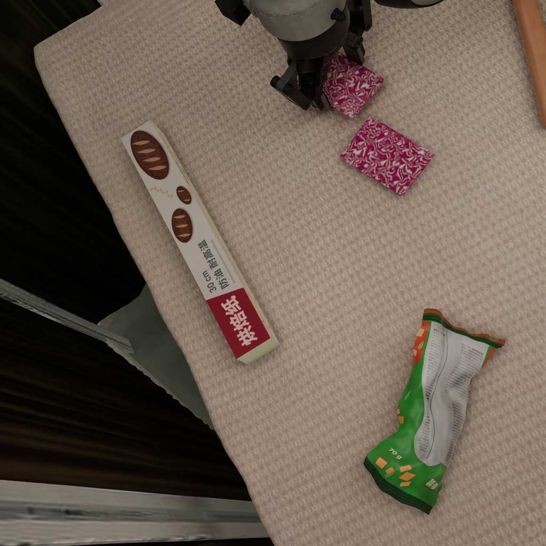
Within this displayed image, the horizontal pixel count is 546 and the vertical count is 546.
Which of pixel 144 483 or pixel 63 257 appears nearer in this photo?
pixel 144 483

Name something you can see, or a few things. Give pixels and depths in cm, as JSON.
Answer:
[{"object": "playing card", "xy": [403, 162], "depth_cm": 95.6}]

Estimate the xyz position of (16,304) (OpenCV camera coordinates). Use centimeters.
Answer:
(-40.9, 5.1, 139.3)

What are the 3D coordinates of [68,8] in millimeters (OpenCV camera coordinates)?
(-311, -401, 1327)

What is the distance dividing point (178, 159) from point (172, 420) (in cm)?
49.8

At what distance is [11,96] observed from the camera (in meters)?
1.182

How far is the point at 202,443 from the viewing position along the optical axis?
4.539 ft

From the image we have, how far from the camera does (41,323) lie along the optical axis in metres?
1.377

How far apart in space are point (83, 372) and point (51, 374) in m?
0.152

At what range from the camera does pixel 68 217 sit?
1.386 meters

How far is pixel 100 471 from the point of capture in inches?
35.39

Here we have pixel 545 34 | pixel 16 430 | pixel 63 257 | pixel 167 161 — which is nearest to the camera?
pixel 16 430

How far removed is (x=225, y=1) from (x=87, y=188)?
0.624m

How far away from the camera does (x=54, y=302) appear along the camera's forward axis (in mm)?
1532

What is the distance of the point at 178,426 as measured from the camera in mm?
1371

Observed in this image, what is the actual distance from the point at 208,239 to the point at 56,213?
482 mm

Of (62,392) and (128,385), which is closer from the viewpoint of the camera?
(62,392)

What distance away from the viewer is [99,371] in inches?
52.50
